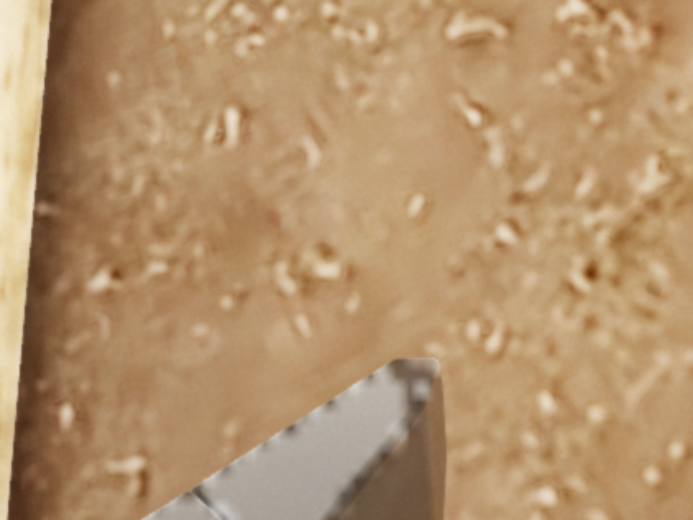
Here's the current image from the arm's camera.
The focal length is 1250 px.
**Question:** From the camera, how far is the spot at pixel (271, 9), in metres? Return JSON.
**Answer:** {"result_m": 0.212}

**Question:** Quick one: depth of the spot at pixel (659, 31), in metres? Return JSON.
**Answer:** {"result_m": 0.190}

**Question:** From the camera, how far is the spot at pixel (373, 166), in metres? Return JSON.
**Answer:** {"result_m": 0.198}

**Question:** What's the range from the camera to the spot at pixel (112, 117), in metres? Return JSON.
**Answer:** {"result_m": 0.215}

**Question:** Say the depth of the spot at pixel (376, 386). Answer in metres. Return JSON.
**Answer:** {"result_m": 0.102}

